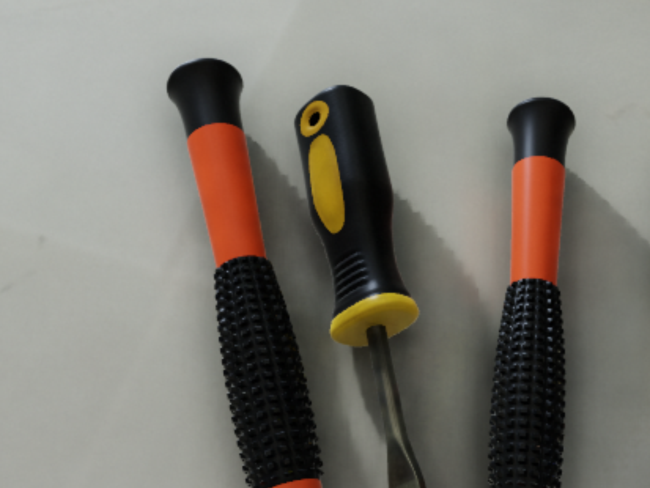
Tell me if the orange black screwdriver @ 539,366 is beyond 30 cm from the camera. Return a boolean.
False
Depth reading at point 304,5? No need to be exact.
20 cm
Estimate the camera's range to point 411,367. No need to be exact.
15 cm
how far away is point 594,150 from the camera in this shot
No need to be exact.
18 cm
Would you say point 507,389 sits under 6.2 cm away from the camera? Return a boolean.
False
